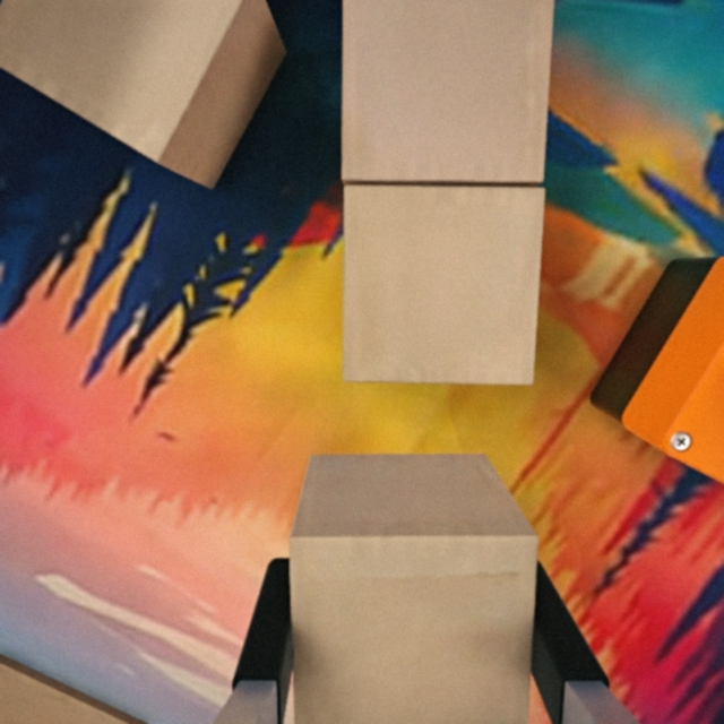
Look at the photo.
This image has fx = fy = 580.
- camera-nearest of the wooden block at <425, 260> and the spot at pixel <553, 364>: the wooden block at <425, 260>
- the spot at pixel <125, 354> z distance from camera: 9.3 inches
- depth of the spot at pixel <353, 118>: 6.5 inches
- the spot at pixel <353, 118> to the wooden block at <425, 260> straight line: 1.8 inches
- lens-to-spot at pixel <638, 404> distance: 7.8 inches
- direct distance the spot at pixel <714, 226>–the spot at pixel <553, 364>: 3.2 inches
- the spot at pixel <307, 132> to the spot at pixel <125, 354> dist: 4.5 inches
